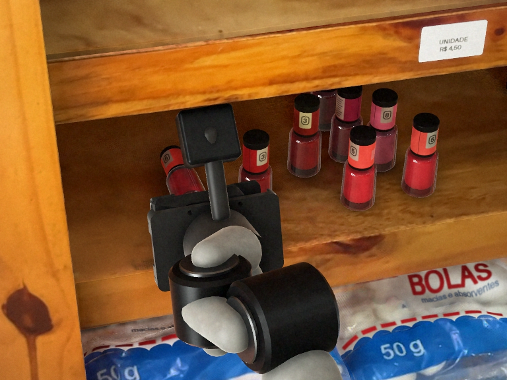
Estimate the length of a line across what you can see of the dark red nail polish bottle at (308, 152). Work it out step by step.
Actual span ≈ 2.9 cm
Endpoints: (287, 151), (320, 153)
Apparent span = √((320 - 287)² + (153 - 151)²) = 33 px
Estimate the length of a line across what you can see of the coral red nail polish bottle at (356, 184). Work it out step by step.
Actual span ≈ 2.8 cm
Endpoints: (342, 184), (375, 186)
Apparent span = √((375 - 342)² + (186 - 184)²) = 33 px
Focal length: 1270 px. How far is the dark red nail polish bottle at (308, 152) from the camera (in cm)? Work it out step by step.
Depth = focal length · actual span / apparent span = 1270 · 2.9 / 33 = 111.6 cm
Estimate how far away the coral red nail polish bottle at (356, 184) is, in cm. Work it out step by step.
Depth = focal length · actual span / apparent span = 1270 · 2.8 / 33 = 107.8 cm
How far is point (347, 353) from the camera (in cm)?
116.4
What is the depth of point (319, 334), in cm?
82.7
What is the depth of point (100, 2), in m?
0.93
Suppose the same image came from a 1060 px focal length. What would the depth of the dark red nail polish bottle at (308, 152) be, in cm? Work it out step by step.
Depth = focal length · actual span / apparent span = 1060 · 2.9 / 33 = 93.2 cm
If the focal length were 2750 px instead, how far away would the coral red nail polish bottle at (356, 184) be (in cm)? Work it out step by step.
Depth = focal length · actual span / apparent span = 2750 · 2.8 / 33 = 233.3 cm
